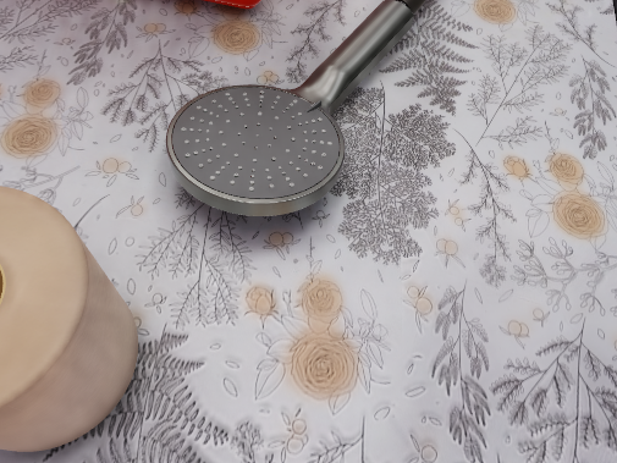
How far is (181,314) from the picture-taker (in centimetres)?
31.6

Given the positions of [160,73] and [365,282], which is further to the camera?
[160,73]

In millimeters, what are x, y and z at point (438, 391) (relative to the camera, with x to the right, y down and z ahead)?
(79, 98, 309)

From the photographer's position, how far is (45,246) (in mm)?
215

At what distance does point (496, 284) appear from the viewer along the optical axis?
346 mm

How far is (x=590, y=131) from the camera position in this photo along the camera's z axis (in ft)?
1.368

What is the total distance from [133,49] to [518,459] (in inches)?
15.89

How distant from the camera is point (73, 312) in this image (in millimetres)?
203

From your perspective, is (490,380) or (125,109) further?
(125,109)

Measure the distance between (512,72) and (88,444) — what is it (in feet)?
1.385

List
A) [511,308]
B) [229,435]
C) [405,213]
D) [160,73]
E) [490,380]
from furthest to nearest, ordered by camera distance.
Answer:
[160,73], [405,213], [511,308], [490,380], [229,435]

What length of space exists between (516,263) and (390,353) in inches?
4.48

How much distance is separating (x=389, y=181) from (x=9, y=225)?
250 millimetres

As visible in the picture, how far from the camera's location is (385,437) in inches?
11.57

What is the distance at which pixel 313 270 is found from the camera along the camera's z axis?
0.338m

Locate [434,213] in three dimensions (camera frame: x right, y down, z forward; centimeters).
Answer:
(9.0, -1.3, 36.8)

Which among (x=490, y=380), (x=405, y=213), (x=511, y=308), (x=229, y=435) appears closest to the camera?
(x=229, y=435)

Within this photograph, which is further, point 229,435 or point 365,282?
point 365,282

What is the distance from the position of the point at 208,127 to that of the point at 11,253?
16.6cm

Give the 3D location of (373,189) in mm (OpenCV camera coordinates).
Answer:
(47, -30, 372)

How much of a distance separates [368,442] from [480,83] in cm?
30.2

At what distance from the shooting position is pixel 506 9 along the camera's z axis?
0.476 m

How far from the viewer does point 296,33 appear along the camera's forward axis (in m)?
0.438
